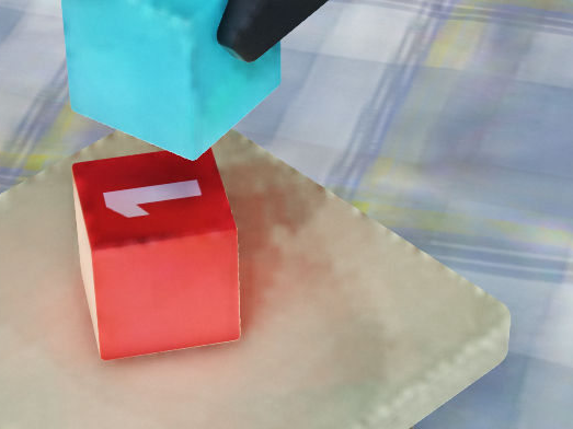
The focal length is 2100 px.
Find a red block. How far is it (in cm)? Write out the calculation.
Position in the image: (185, 258)
Edge pixels: (145, 153), (173, 350)
Size in the image = sqrt((173 - 145)^2 + (350 - 153)^2) = 199 px
Actual size: about 4.1 cm
Distance from the camera = focal length * actual size / size in the image = 2100 * 4.1 / 199 = 43.3 cm
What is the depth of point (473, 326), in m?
0.440
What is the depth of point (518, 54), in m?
0.599
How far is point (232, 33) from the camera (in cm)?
36.8
